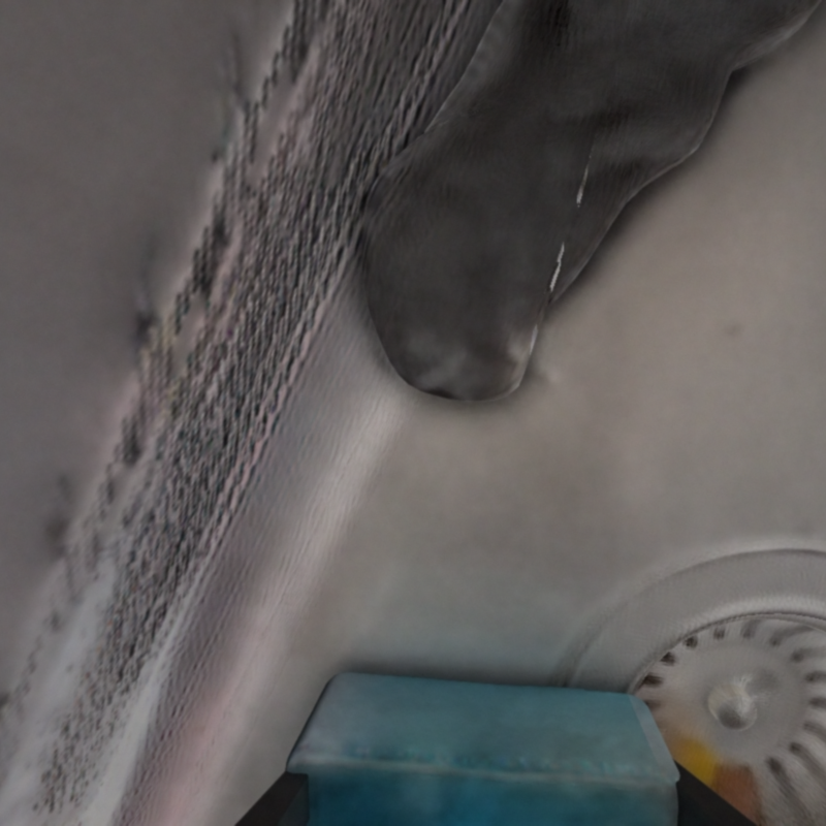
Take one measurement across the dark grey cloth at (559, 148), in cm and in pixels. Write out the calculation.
True size ≈ 3.9 cm
Edge pixels: (463, 73), (627, 202)
Size in pixels = √((627 − 463)² + (202 − 73)²) = 209 px
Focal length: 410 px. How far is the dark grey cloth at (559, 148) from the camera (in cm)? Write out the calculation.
Distance = focal length × true size ÷ size in pixels = 410 × 3.9 ÷ 209 = 7.7 cm
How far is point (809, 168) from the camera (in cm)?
8.8
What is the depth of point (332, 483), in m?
0.102
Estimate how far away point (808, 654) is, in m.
0.118
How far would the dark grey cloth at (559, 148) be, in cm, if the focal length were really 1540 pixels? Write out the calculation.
Distance = focal length × true size ÷ size in pixels = 1540 × 3.9 ÷ 209 = 28.7 cm
